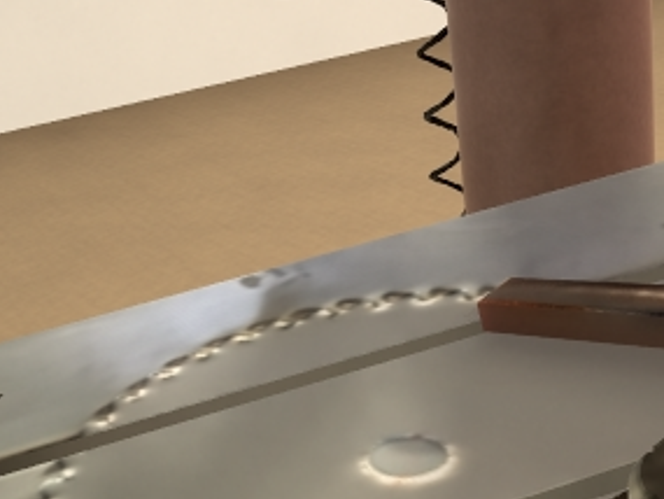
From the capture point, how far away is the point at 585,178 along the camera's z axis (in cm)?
96.7

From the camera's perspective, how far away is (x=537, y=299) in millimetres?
352

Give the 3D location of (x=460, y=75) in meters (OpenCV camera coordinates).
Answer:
(0.100, -0.136, 0.989)

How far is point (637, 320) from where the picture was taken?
333 millimetres

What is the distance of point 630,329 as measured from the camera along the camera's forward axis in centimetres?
33.6

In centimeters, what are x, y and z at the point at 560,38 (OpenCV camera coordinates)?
(16.6, -15.4, 92.4)

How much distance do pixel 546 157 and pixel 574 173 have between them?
1.00 inches

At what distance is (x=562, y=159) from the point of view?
961 mm

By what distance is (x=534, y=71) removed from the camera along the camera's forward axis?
0.937m

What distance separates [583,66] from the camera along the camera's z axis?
0.933 meters

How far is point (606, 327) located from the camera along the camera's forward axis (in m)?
0.340

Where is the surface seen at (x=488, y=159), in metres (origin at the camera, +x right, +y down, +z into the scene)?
(0.123, -0.070, 0.990)

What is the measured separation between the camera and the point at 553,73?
0.935 meters
